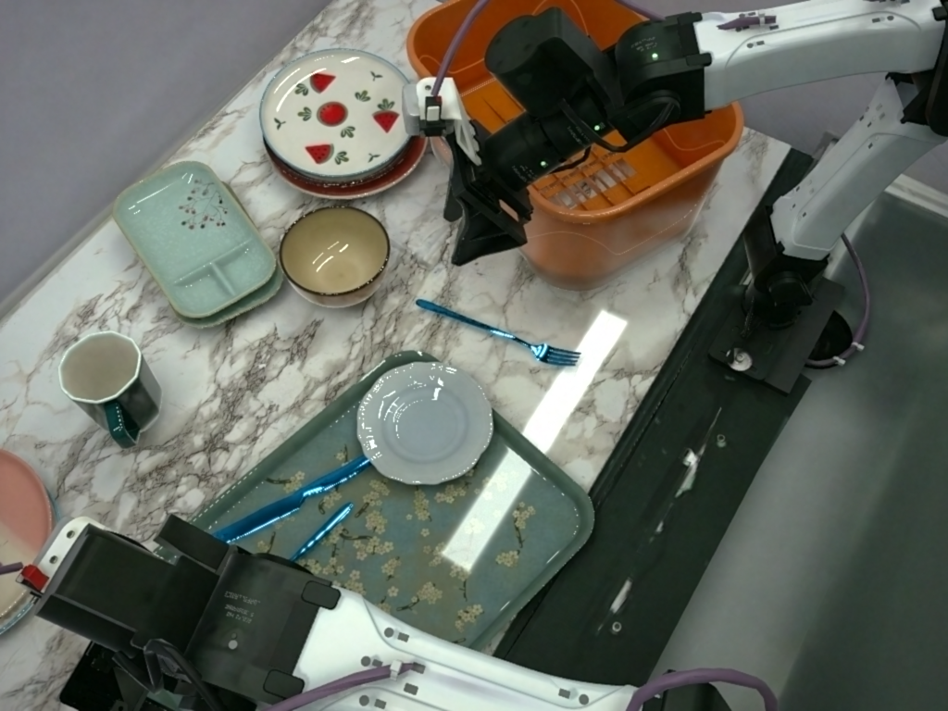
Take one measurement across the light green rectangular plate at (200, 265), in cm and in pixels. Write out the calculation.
Physical size ≈ 13.5 cm
Edges: (147, 268), (239, 206)
Apparent size = √((239 − 147)² + (268 − 206)²) = 111 px
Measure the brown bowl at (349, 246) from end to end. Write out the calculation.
Physical size ≈ 13.1 cm
Edges: (278, 256), (390, 256)
Apparent size = 390 − 278 = 112 px
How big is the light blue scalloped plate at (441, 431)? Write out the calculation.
Physical size ≈ 14.8 cm
Edges: (357, 423), (492, 423)
Apparent size = 492 − 357 = 135 px
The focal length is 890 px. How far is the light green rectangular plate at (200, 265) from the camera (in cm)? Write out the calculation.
Depth = focal length × physical size / apparent size = 890 × 13.5 / 111 = 108.2 cm
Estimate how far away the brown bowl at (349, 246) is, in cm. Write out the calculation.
Depth = focal length × physical size / apparent size = 890 × 13.1 / 112 = 104.1 cm
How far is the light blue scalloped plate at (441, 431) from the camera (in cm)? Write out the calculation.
Depth = focal length × physical size / apparent size = 890 × 14.8 / 135 = 97.6 cm
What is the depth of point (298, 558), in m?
0.920
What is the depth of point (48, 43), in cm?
98.4
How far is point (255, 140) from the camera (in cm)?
122.3
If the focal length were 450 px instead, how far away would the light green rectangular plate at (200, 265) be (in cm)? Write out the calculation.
Depth = focal length × physical size / apparent size = 450 × 13.5 / 111 = 54.7 cm
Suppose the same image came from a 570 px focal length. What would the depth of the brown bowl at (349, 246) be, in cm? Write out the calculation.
Depth = focal length × physical size / apparent size = 570 × 13.1 / 112 = 66.7 cm
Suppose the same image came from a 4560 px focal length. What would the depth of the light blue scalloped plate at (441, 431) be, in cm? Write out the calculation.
Depth = focal length × physical size / apparent size = 4560 × 14.8 / 135 = 499.9 cm
